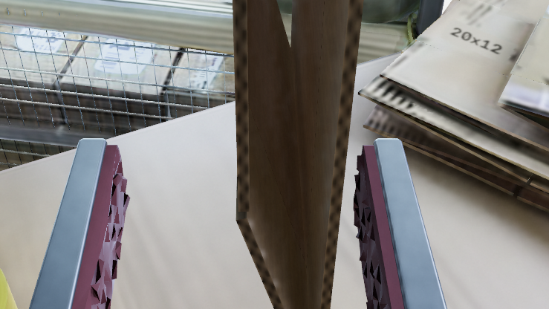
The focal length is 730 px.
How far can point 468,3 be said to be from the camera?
66.6cm

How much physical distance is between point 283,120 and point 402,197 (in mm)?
163

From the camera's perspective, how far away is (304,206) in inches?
10.97

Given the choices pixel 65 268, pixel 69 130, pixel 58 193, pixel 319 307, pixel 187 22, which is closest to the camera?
pixel 65 268

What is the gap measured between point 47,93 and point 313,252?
3.234 feet

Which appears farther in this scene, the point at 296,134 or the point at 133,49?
the point at 133,49

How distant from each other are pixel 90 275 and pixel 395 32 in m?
0.852

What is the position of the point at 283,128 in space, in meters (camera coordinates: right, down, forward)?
(0.003, -0.010, 0.285)

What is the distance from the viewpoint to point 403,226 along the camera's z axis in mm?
125

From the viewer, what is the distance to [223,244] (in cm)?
51.9

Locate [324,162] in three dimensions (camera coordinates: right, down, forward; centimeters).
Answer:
(1.3, 0.2, 19.6)

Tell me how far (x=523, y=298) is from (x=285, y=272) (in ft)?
1.033

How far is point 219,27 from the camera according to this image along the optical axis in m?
0.964

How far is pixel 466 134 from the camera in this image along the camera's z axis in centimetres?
54.8

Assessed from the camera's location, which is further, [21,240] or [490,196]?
[490,196]

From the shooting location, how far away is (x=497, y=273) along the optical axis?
504 millimetres

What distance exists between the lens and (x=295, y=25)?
337mm

